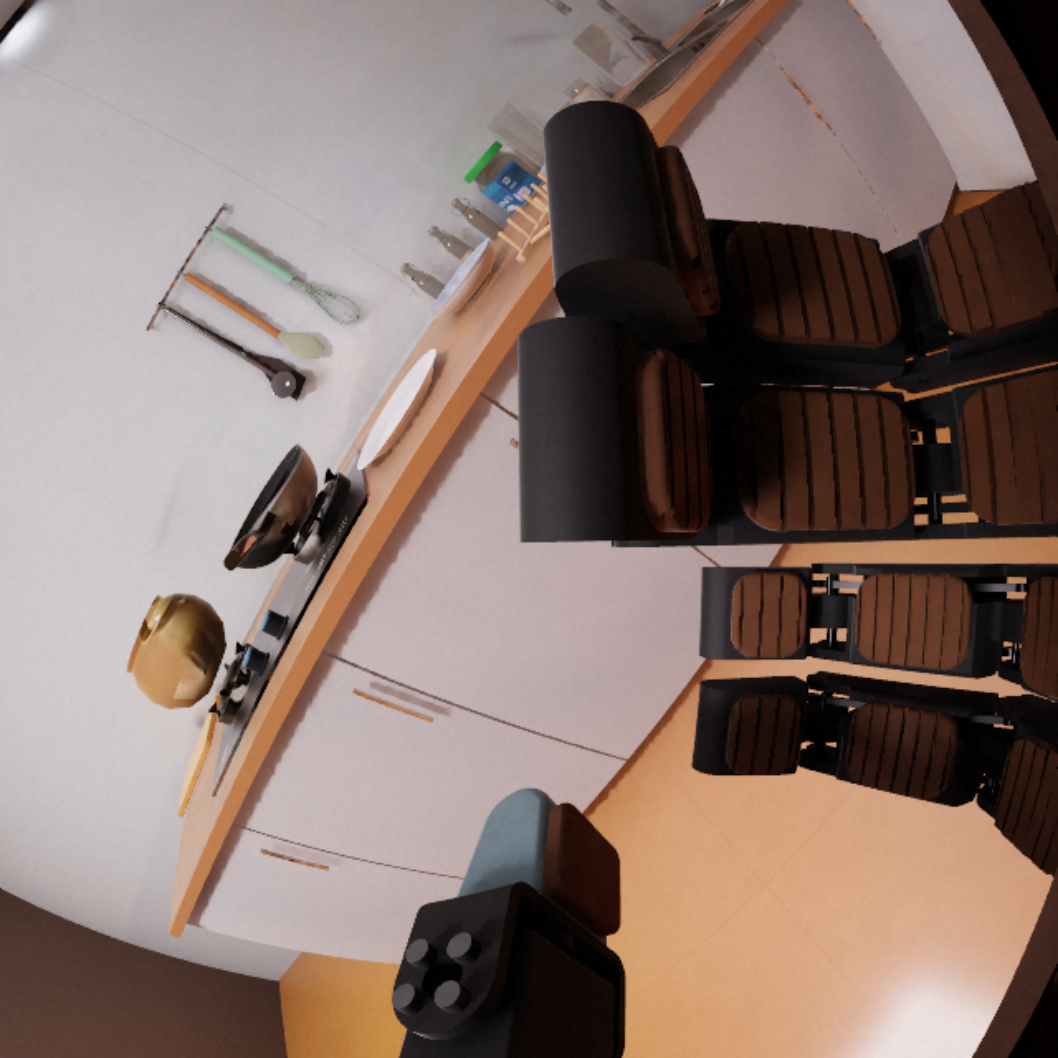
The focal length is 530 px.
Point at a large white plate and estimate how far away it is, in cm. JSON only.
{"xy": [409, 389], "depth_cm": 98.7}
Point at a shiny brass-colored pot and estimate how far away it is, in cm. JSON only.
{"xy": [190, 650], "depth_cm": 89.1}
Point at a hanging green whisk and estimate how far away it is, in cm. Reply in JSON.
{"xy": [250, 255], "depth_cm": 106.5}
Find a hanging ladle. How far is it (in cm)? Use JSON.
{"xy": [281, 384], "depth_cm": 121.5}
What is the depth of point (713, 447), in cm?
6.5
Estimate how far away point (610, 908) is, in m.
0.067
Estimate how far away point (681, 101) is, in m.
0.645
